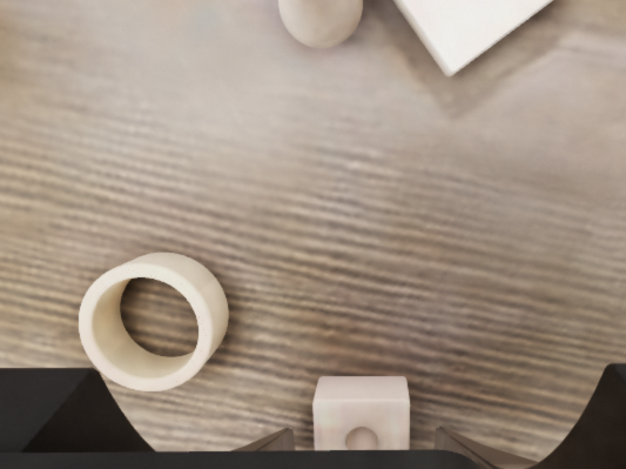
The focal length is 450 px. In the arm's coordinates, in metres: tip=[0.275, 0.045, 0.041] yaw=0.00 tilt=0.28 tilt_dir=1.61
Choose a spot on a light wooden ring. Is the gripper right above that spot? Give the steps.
Light wooden ring: pixel (169, 268)
Where the gripper would land: (365, 427)
Offset right in the image ≈ -0.056 m
Offset up in the image ≈ 0.061 m
Image right, in the arm's axes = (cos(yaw), sin(yaw)) = (cos(0.00), sin(0.00)) = (1.000, 0.000)
Image up, in the arm's axes = (-sin(yaw), cos(yaw)) = (0.000, 1.000)
Move = offset right × image right + offset up × image up = -0.056 × (1.000, 0.000) + 0.061 × (0.000, 1.000) = (-0.056, 0.061) m
Goal = tip + move = (0.275, 0.045) + (-0.056, 0.061) = (0.219, 0.106) m
Distance to move = √((-0.056)² + 0.061²) = 0.083 m
Lined up (within 0.02 m)? 0.083 ≥ 0.02, so no
